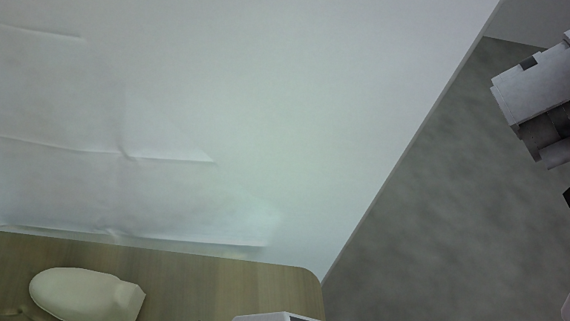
Compute the depth of the spot at pixel (104, 296) in camera coordinates.
~0.70 m.

In this photo, does the beige shoe tree at pixel (80, 304) lie less than 0.3 m from the point the shot was taken from? Answer yes or no.
No.

What's the range from the camera to the spot at pixel (520, 109)?
~0.52 m.

what depth is the spot at pixel (98, 316) at
~0.70 m.

How far into the scene is the spot at pixel (44, 301), counting from the camera?
~0.71 m.

Range to the spot at pixel (536, 140)?
~0.54 m.

